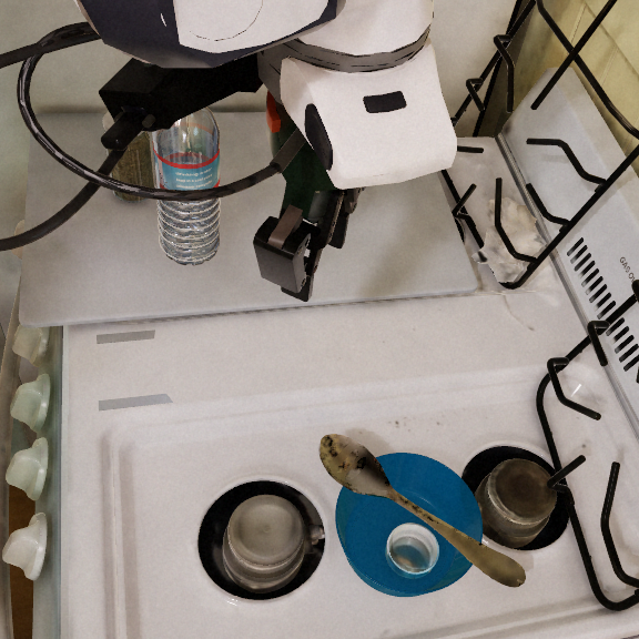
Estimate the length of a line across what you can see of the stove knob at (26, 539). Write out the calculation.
Real size ≈ 2.9 cm
Edges: (12, 532), (45, 550)
Size in the image = √((45 - 12)² + (550 - 532)²) = 38 px
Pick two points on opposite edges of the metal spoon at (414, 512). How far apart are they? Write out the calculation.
Real size ≈ 19.1 cm
Edges: (320, 441), (513, 587)
Size in the image = √((513 - 320)² + (587 - 441)²) = 242 px
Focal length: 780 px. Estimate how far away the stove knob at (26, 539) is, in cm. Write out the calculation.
Depth = focal length × real size / size in the image = 780 × 2.9 / 38 = 59.5 cm
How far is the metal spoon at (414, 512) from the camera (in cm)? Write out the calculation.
Depth = focal length × real size / size in the image = 780 × 19.1 / 242 = 61.6 cm
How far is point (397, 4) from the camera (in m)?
0.354
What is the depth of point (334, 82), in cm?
37.0
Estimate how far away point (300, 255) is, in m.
0.464
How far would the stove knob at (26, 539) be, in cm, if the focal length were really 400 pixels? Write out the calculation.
Depth = focal length × real size / size in the image = 400 × 2.9 / 38 = 30.5 cm
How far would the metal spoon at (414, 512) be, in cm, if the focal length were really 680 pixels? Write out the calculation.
Depth = focal length × real size / size in the image = 680 × 19.1 / 242 = 53.7 cm
